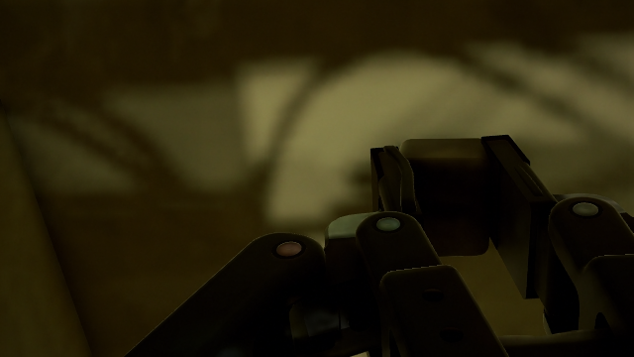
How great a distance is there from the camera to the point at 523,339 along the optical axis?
0.10 meters

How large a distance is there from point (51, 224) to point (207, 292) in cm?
12.3

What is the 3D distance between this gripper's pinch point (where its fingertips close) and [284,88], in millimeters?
51

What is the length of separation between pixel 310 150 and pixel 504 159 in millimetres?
67

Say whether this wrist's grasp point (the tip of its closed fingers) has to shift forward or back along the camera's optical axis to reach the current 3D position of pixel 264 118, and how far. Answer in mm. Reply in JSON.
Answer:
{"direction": "forward", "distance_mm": 26}

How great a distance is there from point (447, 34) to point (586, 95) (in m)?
0.05

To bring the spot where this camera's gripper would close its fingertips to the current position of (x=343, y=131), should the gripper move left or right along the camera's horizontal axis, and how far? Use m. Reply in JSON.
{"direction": "left", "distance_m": 0.022}

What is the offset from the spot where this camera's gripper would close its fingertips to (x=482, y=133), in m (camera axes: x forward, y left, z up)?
(0.033, -0.018, 0.014)

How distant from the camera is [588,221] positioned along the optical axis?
12.1cm

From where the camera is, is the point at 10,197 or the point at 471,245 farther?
the point at 10,197

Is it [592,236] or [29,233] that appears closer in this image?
[592,236]

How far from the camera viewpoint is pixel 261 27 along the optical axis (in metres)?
0.18

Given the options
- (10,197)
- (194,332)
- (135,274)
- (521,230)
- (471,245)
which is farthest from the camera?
(135,274)

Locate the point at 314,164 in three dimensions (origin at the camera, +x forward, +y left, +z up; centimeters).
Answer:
(20.7, 0.1, 0.4)

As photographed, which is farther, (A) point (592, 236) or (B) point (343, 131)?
(B) point (343, 131)

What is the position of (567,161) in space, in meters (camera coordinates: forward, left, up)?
(0.211, -0.076, 0.005)

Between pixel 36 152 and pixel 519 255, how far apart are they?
5.38 inches

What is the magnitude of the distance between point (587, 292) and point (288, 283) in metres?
0.05

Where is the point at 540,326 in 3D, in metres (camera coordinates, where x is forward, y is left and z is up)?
(0.250, -0.080, -0.053)

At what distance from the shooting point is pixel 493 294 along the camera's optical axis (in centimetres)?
24.0

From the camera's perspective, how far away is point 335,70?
0.19m

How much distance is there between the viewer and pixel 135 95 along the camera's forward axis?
0.628 ft

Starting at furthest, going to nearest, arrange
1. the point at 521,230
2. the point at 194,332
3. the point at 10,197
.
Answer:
1. the point at 10,197
2. the point at 521,230
3. the point at 194,332

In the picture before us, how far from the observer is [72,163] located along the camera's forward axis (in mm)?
202

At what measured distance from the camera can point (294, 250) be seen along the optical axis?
4.66 inches

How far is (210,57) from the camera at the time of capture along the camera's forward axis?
186 millimetres

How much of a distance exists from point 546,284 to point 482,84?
0.08 metres
